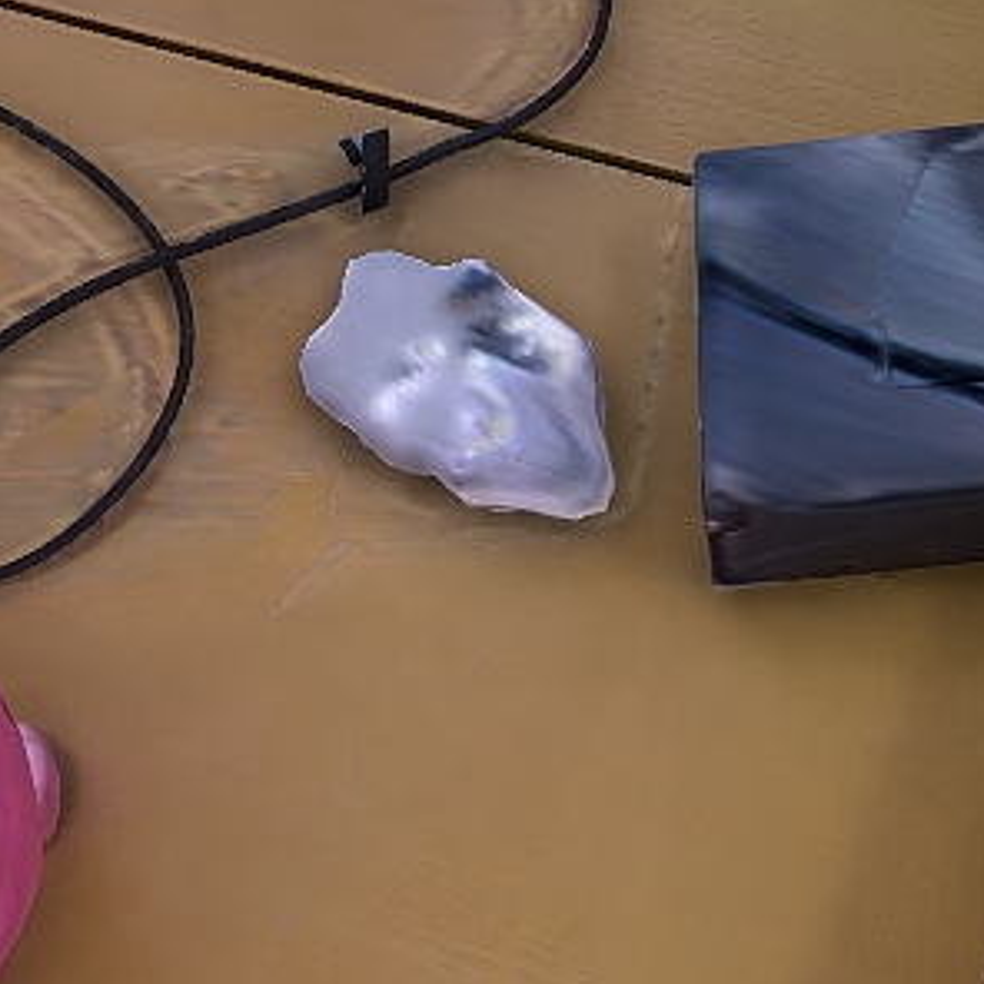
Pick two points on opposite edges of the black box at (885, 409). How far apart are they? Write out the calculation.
Physical span ~ 11.3 cm
Opposite edges: (857, 136), (903, 571)
Span in pixels = sqrt((903 - 857)**2 + (571 - 136)**2) = 437 px
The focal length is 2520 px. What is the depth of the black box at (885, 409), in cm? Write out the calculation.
Distance from the camera = focal length * physical span / span in pixels = 2520 * 11.3 / 437 = 65.2 cm
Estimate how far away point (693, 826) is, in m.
0.631
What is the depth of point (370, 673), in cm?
65.3
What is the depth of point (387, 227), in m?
0.708
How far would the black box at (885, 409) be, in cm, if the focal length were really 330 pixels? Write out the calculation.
Distance from the camera = focal length * physical span / span in pixels = 330 * 11.3 / 437 = 8.5 cm
